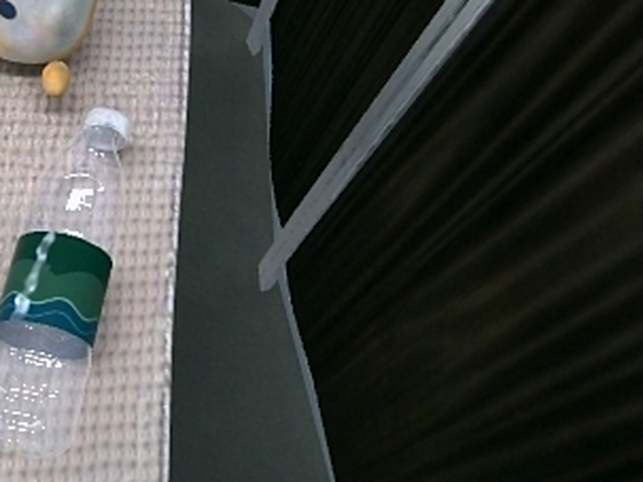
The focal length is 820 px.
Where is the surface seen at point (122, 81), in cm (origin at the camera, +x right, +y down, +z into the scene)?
(-14.8, -11.8, 58.8)

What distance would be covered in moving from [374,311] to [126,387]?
21.22 inches

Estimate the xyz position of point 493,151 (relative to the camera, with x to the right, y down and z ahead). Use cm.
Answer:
(14.4, -7.9, 75.9)

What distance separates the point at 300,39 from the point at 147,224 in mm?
777

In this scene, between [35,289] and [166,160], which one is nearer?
[35,289]

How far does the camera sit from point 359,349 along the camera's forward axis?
1061 mm

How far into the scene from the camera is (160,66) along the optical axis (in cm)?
60.5

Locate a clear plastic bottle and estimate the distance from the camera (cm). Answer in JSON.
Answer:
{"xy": [58, 285], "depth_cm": 44.6}

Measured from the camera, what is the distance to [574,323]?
26.92 inches

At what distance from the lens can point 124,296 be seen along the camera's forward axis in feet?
1.72

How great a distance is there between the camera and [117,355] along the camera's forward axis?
1.660 ft

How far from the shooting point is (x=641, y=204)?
610 millimetres

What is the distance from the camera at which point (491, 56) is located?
2.460ft

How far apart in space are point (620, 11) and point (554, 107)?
93 mm

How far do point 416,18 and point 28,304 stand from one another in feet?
1.88

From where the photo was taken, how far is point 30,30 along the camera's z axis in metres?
0.51
